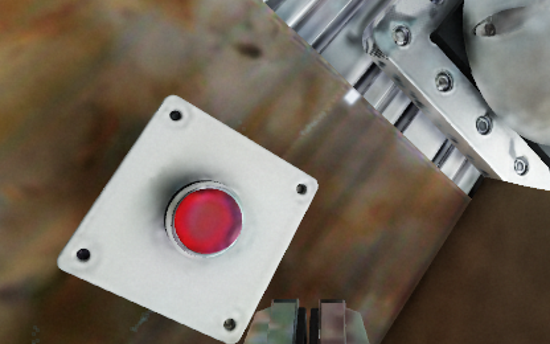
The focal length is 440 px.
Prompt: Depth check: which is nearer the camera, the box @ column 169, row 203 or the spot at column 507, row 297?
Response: The box @ column 169, row 203.

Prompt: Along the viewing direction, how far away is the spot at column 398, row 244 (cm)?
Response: 29.4 centimetres.

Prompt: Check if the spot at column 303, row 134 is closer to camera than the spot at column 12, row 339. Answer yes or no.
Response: No.

